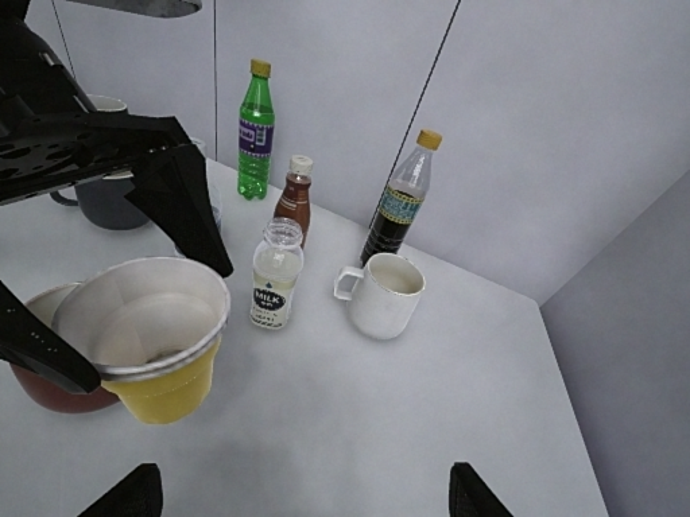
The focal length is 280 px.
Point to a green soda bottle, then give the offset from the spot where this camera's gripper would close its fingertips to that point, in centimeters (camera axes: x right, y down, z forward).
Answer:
(262, 113), offset (-12.6, -32.3, 36.8)

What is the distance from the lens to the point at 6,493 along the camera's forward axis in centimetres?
19.9

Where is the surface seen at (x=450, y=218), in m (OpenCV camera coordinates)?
(0.208, -0.078, 0.544)

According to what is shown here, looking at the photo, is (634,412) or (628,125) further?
(628,125)

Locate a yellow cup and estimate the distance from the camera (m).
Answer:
(140, 346), 0.182 m

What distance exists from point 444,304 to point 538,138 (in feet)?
0.997

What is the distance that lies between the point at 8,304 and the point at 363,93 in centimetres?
51.6

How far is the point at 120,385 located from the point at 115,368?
2.1 centimetres

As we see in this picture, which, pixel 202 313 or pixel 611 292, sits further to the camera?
pixel 611 292

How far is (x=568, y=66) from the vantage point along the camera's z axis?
0.382m

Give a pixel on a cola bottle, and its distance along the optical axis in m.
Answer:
(407, 194), 0.392 m

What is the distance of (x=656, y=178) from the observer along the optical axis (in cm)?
41.7

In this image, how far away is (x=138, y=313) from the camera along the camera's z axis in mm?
169

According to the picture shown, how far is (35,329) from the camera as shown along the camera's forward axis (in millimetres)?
92

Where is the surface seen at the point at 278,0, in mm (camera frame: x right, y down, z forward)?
(-110, -424, 456)

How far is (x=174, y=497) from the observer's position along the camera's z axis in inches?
8.67

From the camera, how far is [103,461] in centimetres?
22.5

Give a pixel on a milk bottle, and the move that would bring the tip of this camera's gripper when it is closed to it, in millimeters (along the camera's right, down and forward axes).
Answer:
(271,303), offset (-72, -27, 224)

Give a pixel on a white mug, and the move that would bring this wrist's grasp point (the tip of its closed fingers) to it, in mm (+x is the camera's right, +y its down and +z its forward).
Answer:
(373,304), offset (51, -20, 258)

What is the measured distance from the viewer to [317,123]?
0.535 meters

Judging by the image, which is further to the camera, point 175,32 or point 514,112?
point 175,32

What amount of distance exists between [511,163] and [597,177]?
127 mm
